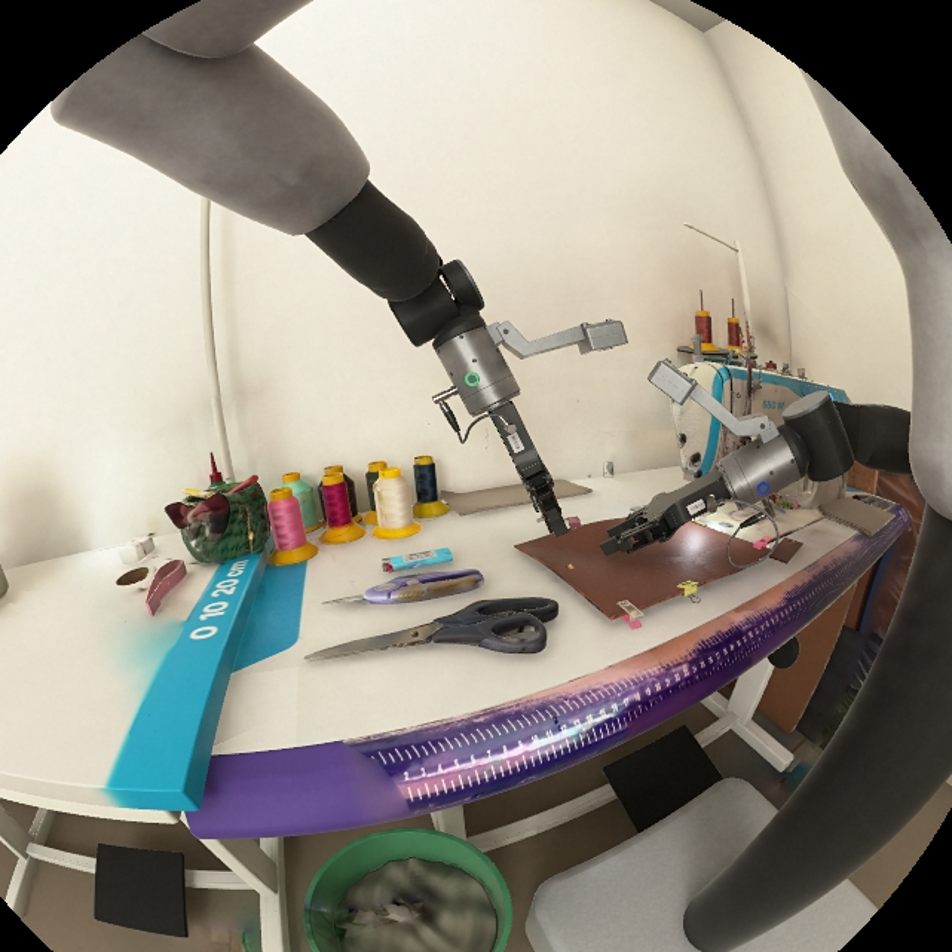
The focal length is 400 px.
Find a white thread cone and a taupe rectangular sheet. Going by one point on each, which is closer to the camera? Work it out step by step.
White thread cone: pixel (394, 502), depth ≈ 52.9 cm
Taupe rectangular sheet: pixel (875, 520), depth ≈ 39.5 cm
Comparison: 39.5 < 52.9
Closer: taupe rectangular sheet
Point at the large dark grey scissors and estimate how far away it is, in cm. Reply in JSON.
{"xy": [465, 631], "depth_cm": 30.0}
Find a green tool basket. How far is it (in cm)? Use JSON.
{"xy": [214, 526], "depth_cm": 41.8}
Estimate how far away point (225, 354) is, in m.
0.533
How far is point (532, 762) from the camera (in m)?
0.208
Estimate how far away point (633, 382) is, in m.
0.745
